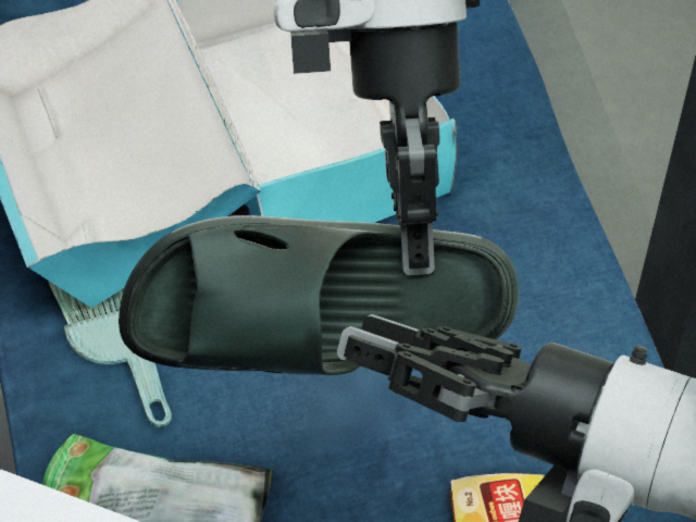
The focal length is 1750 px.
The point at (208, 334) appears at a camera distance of 1.20 m.
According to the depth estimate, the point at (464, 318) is 1.23 m from the camera.
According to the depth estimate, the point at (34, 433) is 1.55 m from the camera.
